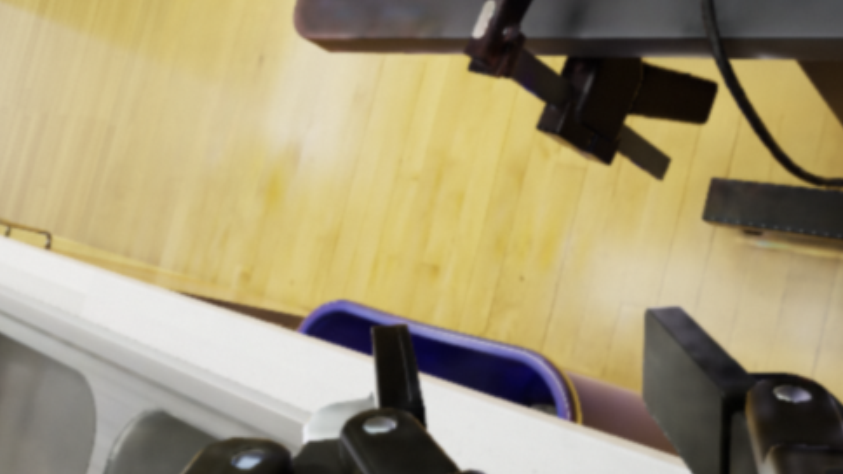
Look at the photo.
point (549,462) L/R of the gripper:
Right.
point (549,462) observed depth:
0.407 m.
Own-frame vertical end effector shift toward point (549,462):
Down.
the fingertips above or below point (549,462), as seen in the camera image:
Above.
